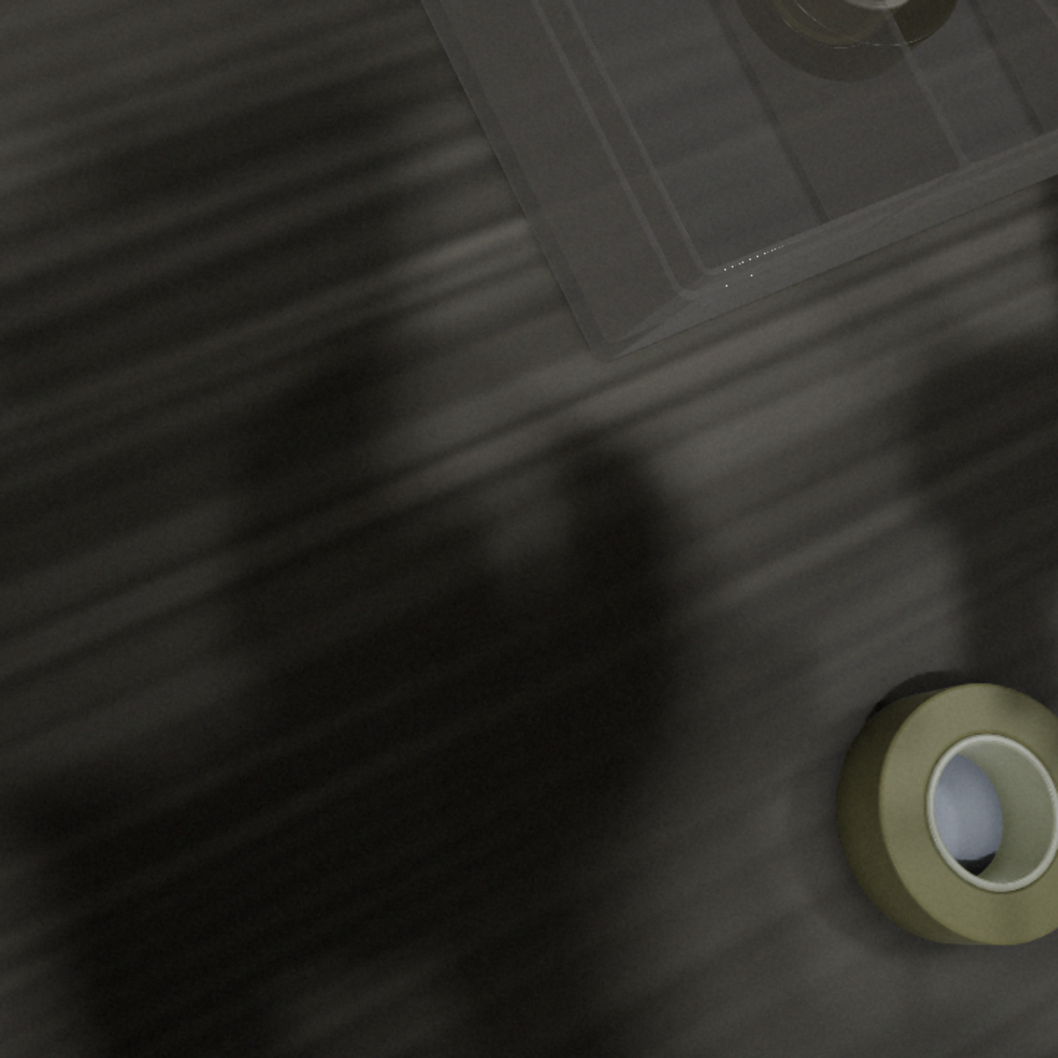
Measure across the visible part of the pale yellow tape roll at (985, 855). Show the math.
Real size ~ 5.4 cm
Edges: (969, 683), (969, 944)
Size in the image = 944 - 683 = 261 px
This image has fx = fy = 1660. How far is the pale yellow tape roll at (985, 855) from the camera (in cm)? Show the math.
Distance from the camera = focal length * real size / size in the image = 1660 * 5.4 / 261 = 34.3 cm
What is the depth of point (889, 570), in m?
0.377
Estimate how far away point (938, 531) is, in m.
0.382
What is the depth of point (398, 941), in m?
0.328
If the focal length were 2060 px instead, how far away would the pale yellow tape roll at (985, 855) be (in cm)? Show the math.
Distance from the camera = focal length * real size / size in the image = 2060 * 5.4 / 261 = 42.6 cm
